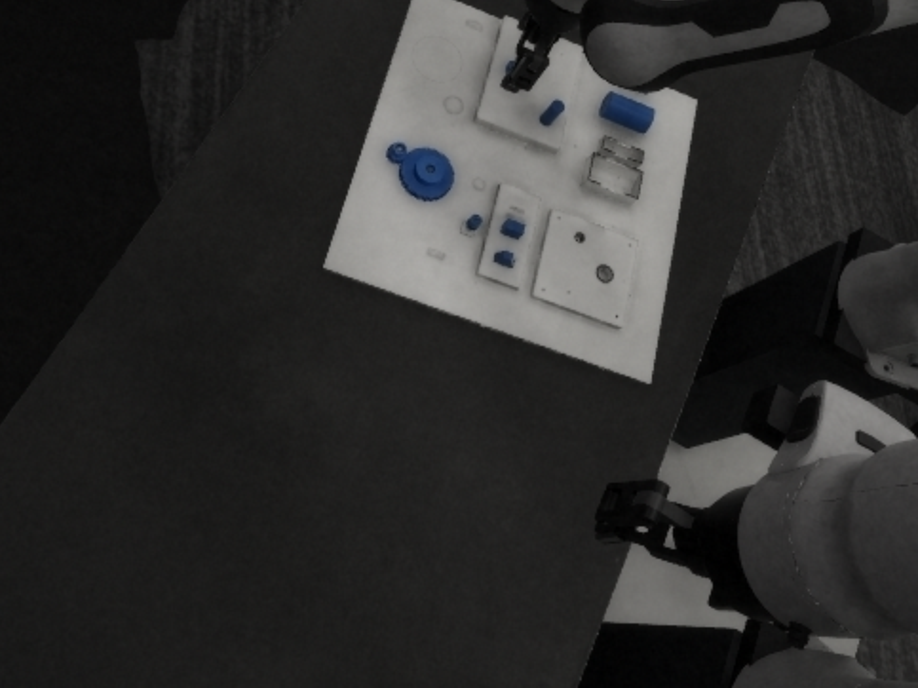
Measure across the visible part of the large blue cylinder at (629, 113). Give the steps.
Real span ~ 6.4 cm
Edges: (601, 102), (651, 122)
Span in the image = sqrt((651 - 601)**2 + (122 - 102)**2) = 54 px
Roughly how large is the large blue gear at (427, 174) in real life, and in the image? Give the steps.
Real span ~ 6.2 cm
Edges: (407, 154), (446, 193)
Span in the image = sqrt((446 - 407)**2 + (193 - 154)**2) = 55 px
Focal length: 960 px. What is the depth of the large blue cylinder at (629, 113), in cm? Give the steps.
Depth = focal length * real span / span in the image = 960 * 6.4 / 54 = 113.8 cm
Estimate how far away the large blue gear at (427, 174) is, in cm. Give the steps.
Depth = focal length * real span / span in the image = 960 * 6.2 / 55 = 108.2 cm
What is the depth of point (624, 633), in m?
1.21
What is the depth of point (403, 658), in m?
0.90
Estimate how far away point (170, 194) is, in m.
0.99
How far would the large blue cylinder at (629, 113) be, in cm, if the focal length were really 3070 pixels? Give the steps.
Depth = focal length * real span / span in the image = 3070 * 6.4 / 54 = 363.9 cm
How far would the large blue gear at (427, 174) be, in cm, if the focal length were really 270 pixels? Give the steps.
Depth = focal length * real span / span in the image = 270 * 6.2 / 55 = 30.4 cm
